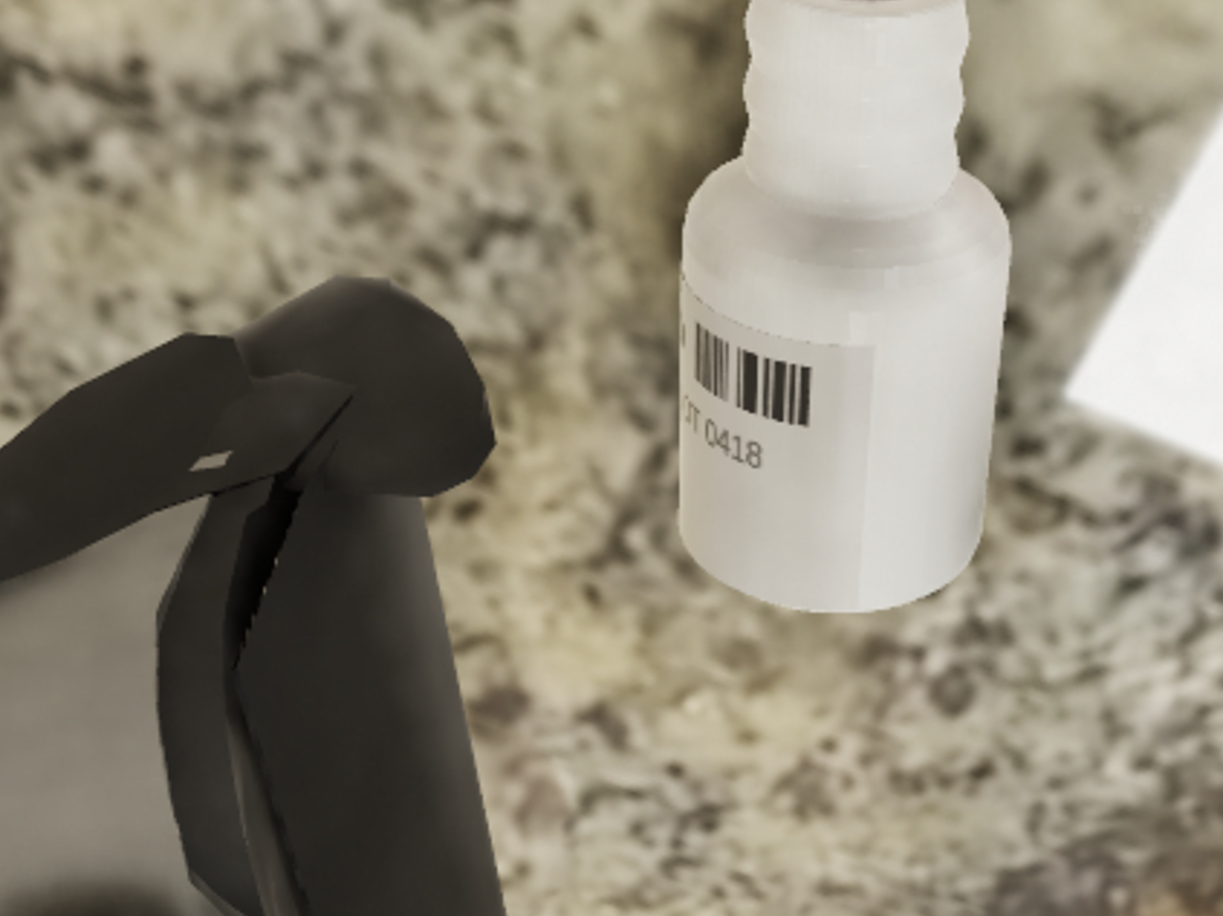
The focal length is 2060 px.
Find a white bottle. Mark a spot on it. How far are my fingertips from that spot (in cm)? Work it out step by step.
Where the fingertips would meet: pixel (921, 555), depth ~ 13.0 cm
White bottle: pixel (848, 327), depth ~ 19.1 cm
Ahead = object depth - fingertip depth = 19.1 - 13.0 = 6.1 cm
Right of the fingertips ~ -0.6 cm
Down from the fingertips ~ -2.0 cm
Distance = sqrt(ahead**2 + right**2 + down**2) = sqrt(6.1**2 + (-0.6)**2 + (-2.0)**2) = 6.4 cm
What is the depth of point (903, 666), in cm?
25.3
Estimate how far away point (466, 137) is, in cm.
21.7
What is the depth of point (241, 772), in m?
0.086
